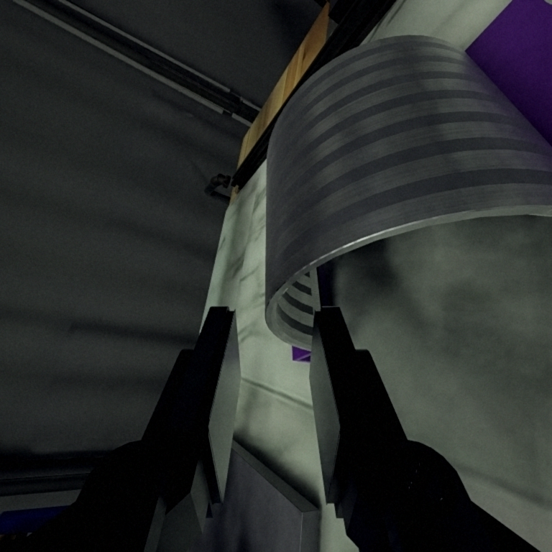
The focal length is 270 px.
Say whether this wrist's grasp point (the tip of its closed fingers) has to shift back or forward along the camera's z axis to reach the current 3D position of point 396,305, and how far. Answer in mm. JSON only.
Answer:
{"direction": "forward", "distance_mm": 38}

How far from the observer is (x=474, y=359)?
0.093 m

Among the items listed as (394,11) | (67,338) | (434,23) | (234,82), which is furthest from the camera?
(234,82)

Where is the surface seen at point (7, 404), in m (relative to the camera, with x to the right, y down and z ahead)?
(-0.426, 0.204, 0.428)

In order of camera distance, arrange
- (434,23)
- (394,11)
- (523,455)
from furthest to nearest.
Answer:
1. (394,11)
2. (434,23)
3. (523,455)

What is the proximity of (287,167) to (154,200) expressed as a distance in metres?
0.574

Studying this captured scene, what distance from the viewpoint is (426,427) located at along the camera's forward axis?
0.330ft

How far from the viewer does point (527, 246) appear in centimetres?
8.8

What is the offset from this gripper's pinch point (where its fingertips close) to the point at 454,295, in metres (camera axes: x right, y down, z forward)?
(0.069, -0.014, 0.016)

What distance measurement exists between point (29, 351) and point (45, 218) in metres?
0.234

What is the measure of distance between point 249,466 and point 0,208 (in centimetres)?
59.3

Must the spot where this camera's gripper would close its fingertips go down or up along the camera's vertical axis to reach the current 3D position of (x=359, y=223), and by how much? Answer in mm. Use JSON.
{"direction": "up", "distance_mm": 34}

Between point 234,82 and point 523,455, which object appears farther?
point 234,82

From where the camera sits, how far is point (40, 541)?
0.129 ft

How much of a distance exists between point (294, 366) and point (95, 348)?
469 millimetres

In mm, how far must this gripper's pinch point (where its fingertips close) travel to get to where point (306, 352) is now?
62

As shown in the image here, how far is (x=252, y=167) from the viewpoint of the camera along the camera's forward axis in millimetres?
399

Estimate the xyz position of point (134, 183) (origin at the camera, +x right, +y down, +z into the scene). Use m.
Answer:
(-0.304, -0.198, 0.577)

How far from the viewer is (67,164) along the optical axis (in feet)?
1.719

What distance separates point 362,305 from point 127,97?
726 millimetres

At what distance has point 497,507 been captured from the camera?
7.8 centimetres

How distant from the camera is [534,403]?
7.7 cm

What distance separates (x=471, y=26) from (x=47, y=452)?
692 millimetres

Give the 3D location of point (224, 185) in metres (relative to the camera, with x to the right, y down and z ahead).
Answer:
(-0.085, -0.150, 0.444)

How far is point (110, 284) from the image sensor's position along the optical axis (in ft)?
1.720

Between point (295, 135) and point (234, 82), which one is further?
point (234, 82)

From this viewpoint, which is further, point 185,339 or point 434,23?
point 185,339
